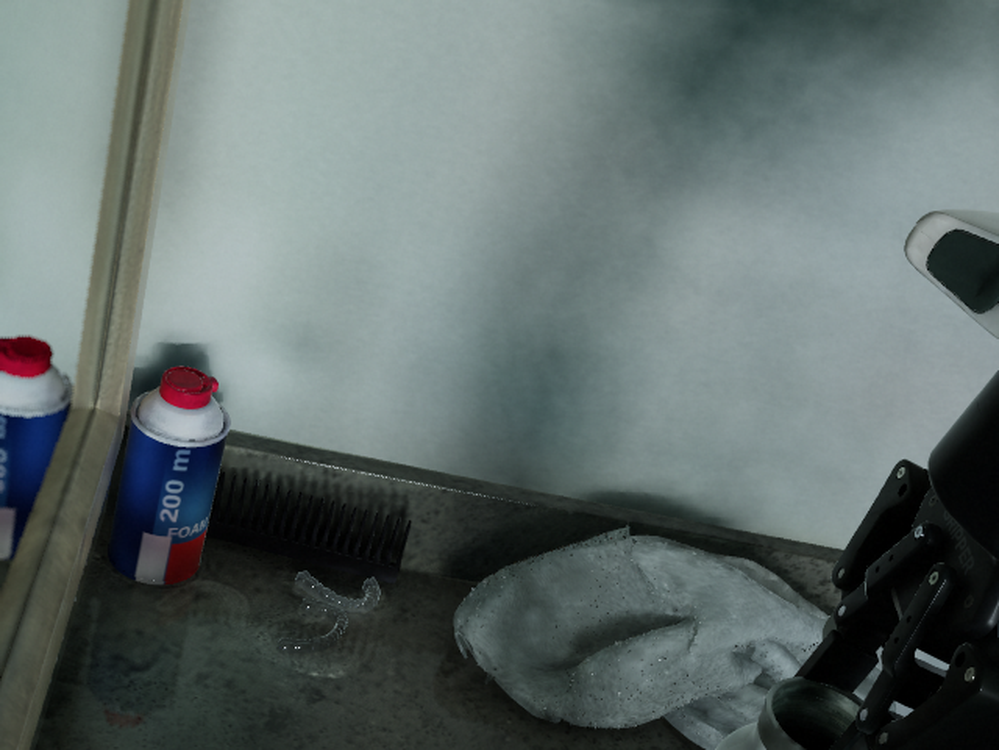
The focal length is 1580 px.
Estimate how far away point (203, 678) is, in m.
1.002
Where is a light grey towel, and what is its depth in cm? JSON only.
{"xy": [682, 608], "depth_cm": 103.7}
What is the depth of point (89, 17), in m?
0.618
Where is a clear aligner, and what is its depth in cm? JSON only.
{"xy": [297, 647], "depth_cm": 104.1}
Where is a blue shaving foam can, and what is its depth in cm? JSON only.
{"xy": [169, 519], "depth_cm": 104.0}
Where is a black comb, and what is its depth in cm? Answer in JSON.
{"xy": [322, 552], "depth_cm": 111.9}
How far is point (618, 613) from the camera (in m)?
1.064
